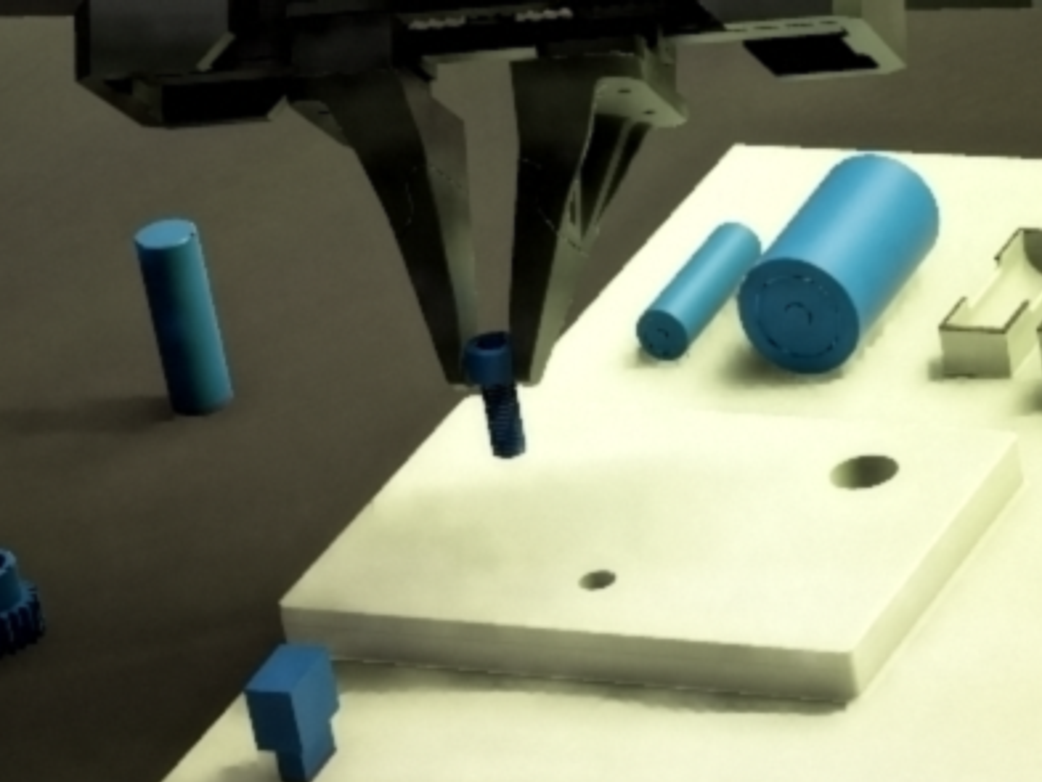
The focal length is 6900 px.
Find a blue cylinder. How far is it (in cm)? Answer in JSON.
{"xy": [168, 279], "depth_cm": 175.4}
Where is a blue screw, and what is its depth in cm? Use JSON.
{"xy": [491, 369], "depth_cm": 159.1}
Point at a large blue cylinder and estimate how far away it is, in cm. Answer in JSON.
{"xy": [820, 287], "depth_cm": 170.9}
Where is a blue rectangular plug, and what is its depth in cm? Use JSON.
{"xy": [292, 725], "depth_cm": 157.5}
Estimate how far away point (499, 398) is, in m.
1.60
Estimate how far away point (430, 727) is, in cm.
160.1
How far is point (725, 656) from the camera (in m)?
1.59
